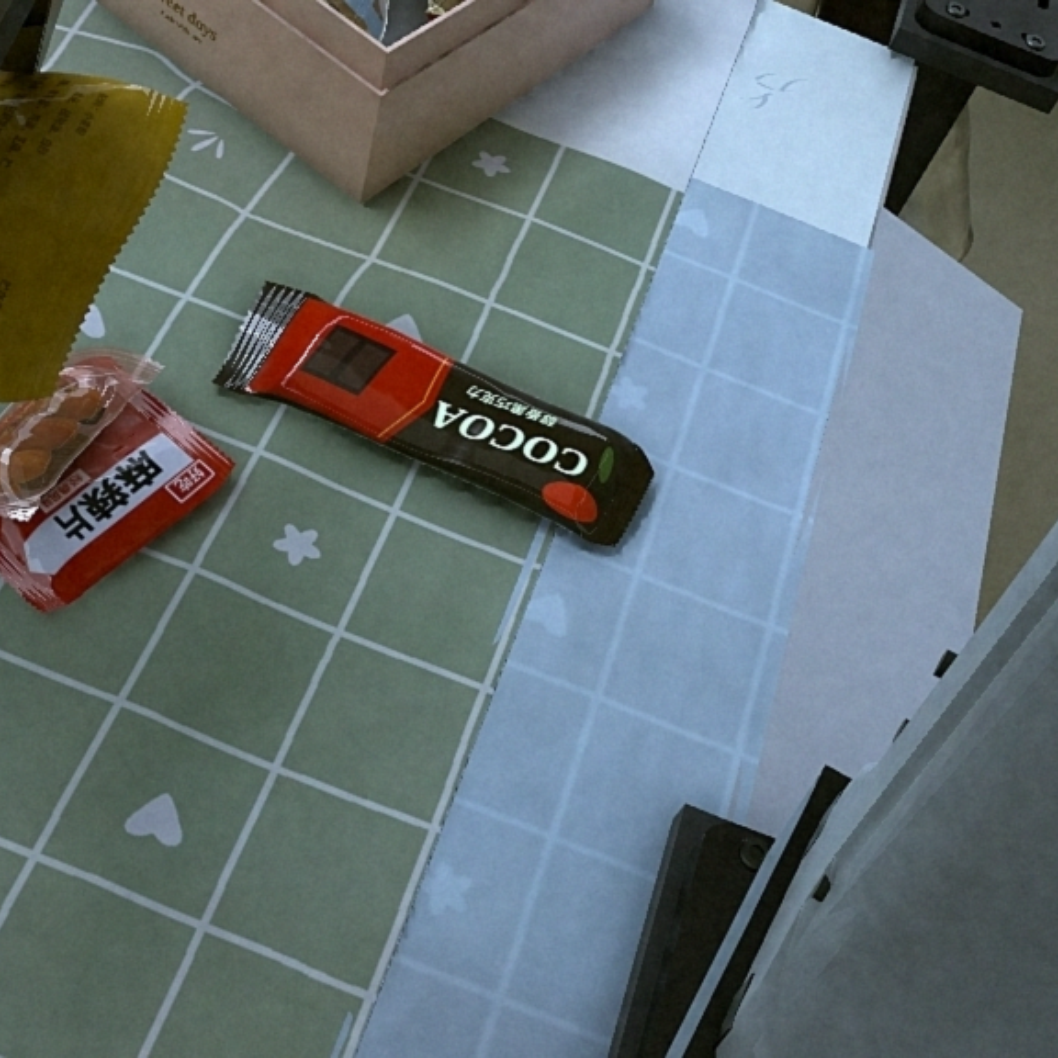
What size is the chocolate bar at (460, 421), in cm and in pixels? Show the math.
True size ≈ 14.7 cm
Edges: (239, 328), (642, 498)
Size in pixels = sqrt((642 - 239)^2 + (498 - 328)^2) = 437 px
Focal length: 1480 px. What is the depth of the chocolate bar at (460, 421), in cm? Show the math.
Distance from the camera = focal length * true size / size in pixels = 1480 * 14.7 / 437 = 49.8 cm
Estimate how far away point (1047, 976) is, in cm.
18.0
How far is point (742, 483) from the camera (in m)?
0.52
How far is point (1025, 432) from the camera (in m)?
1.66
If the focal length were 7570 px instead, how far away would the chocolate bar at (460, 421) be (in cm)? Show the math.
Distance from the camera = focal length * true size / size in pixels = 7570 * 14.7 / 437 = 254.6 cm
